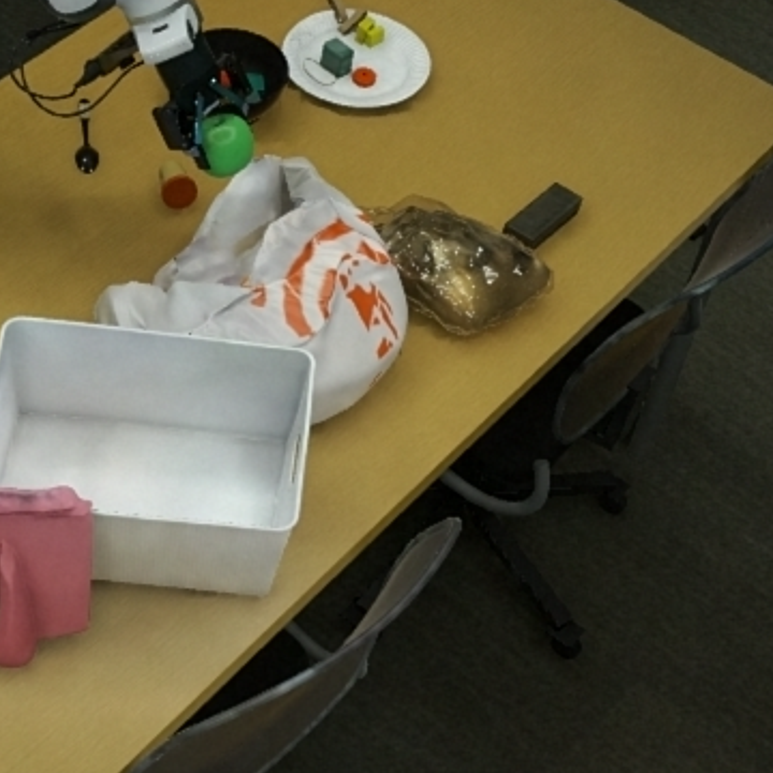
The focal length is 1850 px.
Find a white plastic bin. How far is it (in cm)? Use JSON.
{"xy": [209, 445], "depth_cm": 233.0}
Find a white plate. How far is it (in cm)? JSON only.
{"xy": [387, 56], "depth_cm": 281.9}
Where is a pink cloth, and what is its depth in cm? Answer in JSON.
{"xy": [31, 565], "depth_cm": 206.9}
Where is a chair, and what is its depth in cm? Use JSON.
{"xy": [522, 449], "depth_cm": 284.1}
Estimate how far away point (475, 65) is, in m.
2.834
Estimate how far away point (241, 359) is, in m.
2.240
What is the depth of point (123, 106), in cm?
269.4
